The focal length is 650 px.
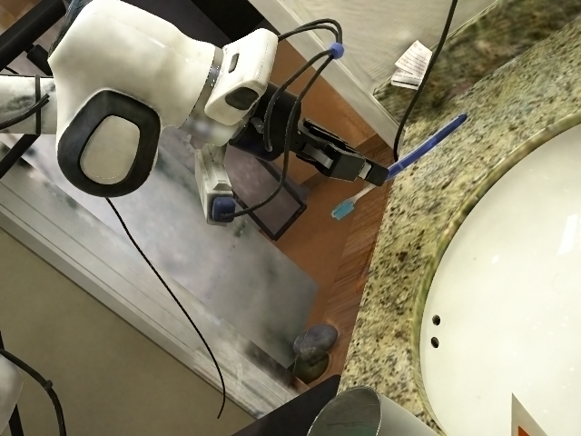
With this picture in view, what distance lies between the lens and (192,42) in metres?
0.607

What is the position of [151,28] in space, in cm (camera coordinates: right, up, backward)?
(-12.4, 16.9, -57.8)

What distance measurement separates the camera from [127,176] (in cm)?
60.7

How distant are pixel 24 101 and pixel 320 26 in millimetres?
322

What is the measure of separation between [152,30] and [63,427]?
47.7cm

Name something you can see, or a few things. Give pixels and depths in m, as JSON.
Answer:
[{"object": "grey slipper", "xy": [301, 344], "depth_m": 2.555}]

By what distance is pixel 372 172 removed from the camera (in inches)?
27.71

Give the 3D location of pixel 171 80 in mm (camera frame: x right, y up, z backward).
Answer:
(-108, 124, -587)

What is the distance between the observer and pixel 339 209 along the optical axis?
0.716 metres

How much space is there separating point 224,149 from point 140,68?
119 mm

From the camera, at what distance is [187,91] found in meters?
0.592

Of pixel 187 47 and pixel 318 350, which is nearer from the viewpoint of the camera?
pixel 187 47

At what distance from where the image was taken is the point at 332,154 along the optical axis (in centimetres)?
62.8

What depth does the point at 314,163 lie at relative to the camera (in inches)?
26.55

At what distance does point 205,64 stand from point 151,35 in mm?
54

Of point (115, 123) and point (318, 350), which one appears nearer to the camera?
point (115, 123)

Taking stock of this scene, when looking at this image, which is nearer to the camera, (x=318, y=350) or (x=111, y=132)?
(x=111, y=132)

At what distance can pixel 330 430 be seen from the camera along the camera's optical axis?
19.79 inches
